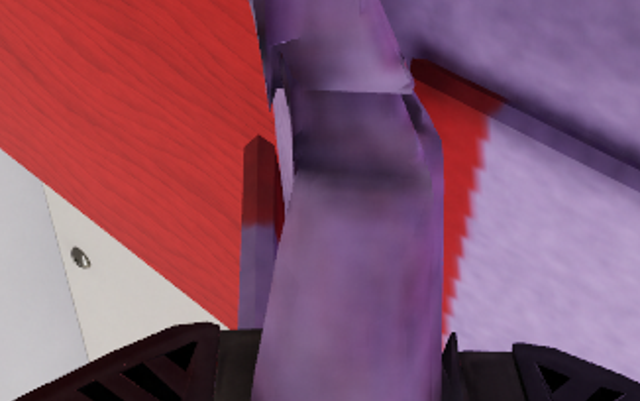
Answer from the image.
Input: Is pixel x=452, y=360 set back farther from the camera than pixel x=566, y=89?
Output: no
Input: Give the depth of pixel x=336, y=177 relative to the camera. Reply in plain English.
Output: Close to 8.6 centimeters.
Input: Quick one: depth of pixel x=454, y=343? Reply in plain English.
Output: It's roughly 9.8 centimeters from the lens.
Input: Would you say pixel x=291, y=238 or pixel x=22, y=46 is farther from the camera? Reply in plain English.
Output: Pixel x=22, y=46, it's more distant.
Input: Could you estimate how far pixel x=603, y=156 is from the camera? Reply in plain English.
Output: Its depth is about 14.6 centimeters.
